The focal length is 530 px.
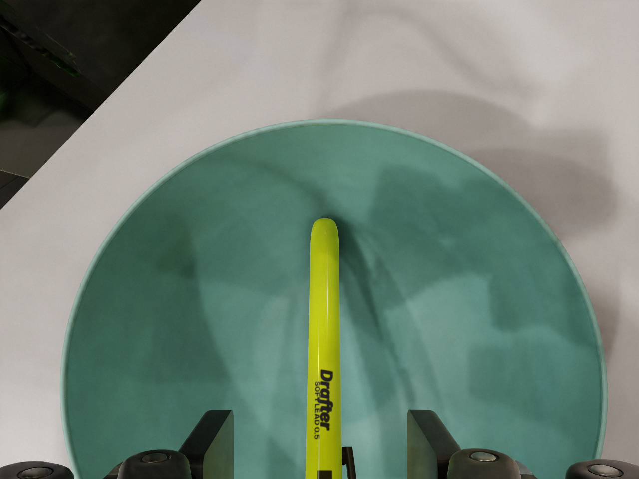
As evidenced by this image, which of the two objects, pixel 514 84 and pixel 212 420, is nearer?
pixel 212 420

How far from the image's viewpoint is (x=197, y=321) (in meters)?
0.221

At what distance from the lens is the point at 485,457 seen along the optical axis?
0.092m

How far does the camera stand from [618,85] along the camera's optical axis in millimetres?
236

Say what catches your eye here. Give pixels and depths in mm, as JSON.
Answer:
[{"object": "yellow green pencil", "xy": [325, 258], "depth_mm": 206}]

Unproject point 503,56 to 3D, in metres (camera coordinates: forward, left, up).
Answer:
(0.236, -0.082, 0.082)

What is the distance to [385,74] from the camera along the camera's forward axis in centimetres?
23.6

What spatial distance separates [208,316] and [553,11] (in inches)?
7.98

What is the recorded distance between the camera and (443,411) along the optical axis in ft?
0.728

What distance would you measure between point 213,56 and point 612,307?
0.208 meters

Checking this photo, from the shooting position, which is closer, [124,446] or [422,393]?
[124,446]

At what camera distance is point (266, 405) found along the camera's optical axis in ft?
0.750

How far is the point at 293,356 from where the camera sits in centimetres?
22.9

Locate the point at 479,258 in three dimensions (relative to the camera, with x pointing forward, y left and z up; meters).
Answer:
(0.209, -0.063, -0.008)

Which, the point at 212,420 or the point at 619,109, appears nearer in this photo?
the point at 212,420

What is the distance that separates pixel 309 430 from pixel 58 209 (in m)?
0.147

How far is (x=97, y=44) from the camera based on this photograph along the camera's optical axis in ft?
3.175

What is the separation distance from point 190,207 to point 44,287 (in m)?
0.089
